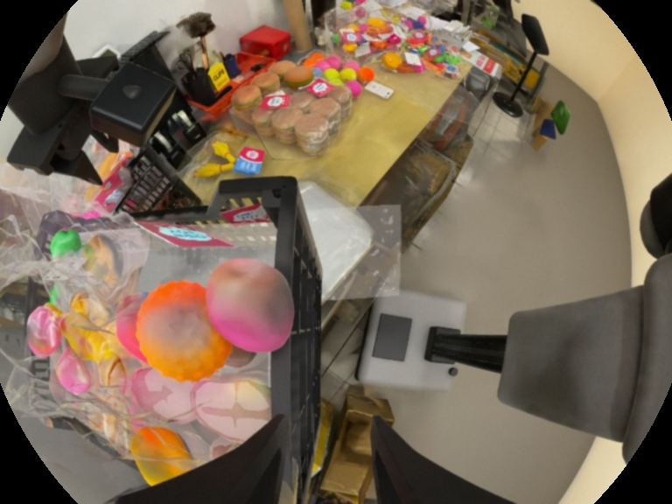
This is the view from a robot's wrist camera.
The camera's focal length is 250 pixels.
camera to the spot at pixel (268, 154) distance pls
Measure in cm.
Depth: 65.7 cm.
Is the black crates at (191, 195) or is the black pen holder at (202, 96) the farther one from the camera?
It would be the black pen holder.
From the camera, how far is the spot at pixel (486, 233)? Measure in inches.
Close to 55.1 in.
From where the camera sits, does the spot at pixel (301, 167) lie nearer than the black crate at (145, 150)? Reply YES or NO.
NO
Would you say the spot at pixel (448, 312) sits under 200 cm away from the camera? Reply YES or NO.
YES
